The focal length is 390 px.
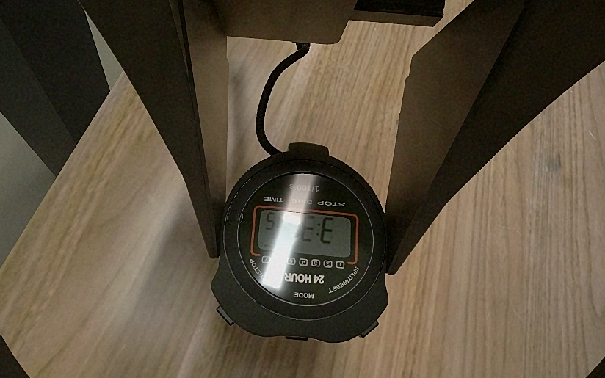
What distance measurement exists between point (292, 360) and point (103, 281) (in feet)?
0.375

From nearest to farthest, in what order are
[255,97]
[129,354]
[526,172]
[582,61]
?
[582,61] → [129,354] → [255,97] → [526,172]

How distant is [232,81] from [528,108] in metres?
0.218

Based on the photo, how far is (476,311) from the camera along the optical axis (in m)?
0.265

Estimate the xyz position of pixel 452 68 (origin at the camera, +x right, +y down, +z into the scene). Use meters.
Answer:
(0.038, -0.031, 0.103)

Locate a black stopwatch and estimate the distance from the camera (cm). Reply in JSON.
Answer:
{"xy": [308, 239], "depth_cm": 13.2}

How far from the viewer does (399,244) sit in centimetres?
12.5

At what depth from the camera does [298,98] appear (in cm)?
28.4

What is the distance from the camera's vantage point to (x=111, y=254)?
0.214m

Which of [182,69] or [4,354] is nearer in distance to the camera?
[4,354]

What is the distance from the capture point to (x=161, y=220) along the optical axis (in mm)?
228

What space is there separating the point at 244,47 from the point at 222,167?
18.4 centimetres

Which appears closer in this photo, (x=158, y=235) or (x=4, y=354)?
(x=4, y=354)

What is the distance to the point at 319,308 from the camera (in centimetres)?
12.5

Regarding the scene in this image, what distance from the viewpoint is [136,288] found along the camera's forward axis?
21.2 cm

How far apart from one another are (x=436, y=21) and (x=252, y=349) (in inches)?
7.24

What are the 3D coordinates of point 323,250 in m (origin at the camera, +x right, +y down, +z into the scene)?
(0.007, 0.021, 0.131)

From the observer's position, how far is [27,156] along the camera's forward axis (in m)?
1.025
